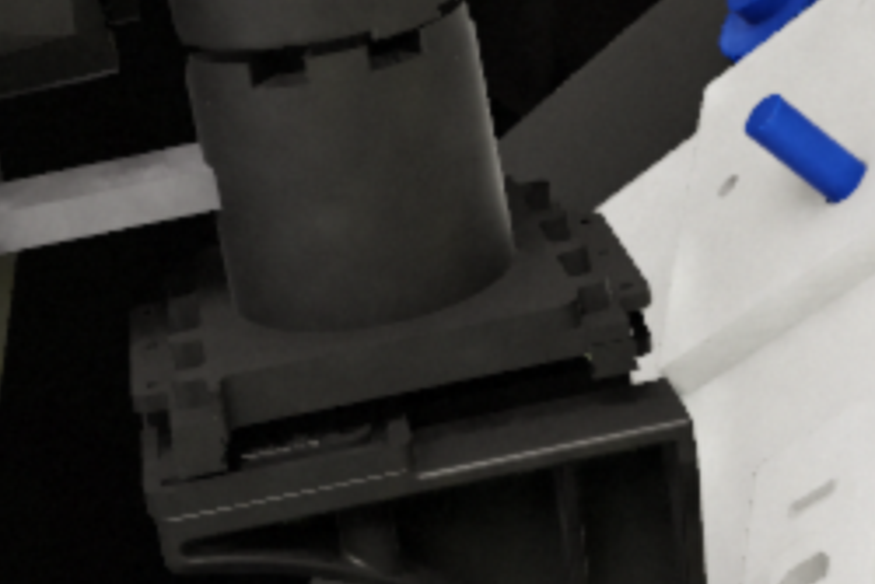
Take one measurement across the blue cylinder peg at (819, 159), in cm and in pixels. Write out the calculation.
True size ≈ 3.9 cm
Opposite edges: (754, 108), (855, 188)
Size in pixels = sqrt((855 - 754)^2 + (188 - 108)^2) = 129 px
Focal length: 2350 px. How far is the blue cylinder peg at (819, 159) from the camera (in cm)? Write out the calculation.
Distance from the camera = focal length * true size / size in pixels = 2350 * 3.9 / 129 = 71.0 cm
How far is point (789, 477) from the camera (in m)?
0.648
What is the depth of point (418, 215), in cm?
43.7
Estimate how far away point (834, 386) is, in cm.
67.7
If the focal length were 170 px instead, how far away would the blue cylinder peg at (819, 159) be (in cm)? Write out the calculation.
Distance from the camera = focal length * true size / size in pixels = 170 * 3.9 / 129 = 5.1 cm
